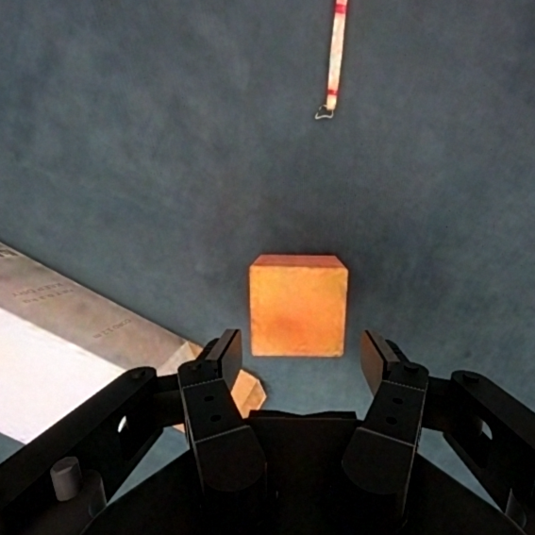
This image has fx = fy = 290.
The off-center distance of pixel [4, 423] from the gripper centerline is 22.5 centimetres left.
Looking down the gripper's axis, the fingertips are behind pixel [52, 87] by 12.6 centimetres.
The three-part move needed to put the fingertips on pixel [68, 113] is 19.3 centimetres left, 14.9 centimetres up and 12.6 centimetres forward.
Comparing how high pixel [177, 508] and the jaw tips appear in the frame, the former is lower.
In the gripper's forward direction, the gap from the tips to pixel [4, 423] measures 4.5 centimetres.
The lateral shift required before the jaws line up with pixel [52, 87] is 20.2 centimetres left.
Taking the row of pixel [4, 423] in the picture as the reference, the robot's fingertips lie above it.
